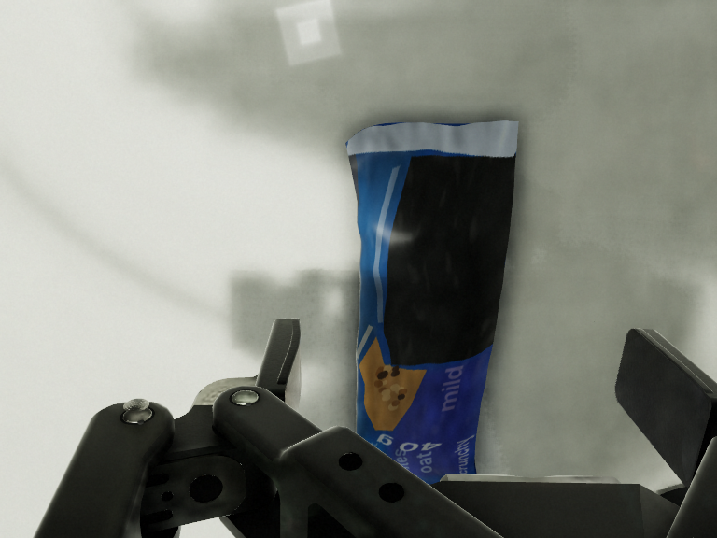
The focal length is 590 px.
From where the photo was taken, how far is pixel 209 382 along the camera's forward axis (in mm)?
216

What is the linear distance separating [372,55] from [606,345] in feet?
0.425

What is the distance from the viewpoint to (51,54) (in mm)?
178

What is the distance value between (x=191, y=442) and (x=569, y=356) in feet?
0.497

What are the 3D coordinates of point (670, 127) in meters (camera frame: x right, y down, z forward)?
(0.099, -0.045, 0.188)

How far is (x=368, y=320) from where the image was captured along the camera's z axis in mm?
196

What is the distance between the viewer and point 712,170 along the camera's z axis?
0.193 meters

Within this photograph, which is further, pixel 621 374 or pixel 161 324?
pixel 161 324

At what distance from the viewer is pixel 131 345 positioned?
0.692ft

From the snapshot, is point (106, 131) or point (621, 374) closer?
point (621, 374)

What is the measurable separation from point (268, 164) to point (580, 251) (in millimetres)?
108

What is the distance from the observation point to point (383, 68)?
0.181m

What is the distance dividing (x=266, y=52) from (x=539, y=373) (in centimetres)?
14.4

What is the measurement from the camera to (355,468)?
0.279ft

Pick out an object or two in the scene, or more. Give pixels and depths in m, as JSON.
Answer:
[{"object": "blue black packet", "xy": [402, 401], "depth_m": 0.204}]

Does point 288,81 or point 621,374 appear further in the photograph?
point 288,81

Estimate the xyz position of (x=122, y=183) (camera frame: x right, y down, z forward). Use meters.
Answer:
(-0.076, -0.028, 0.192)

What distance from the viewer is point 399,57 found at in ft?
0.590
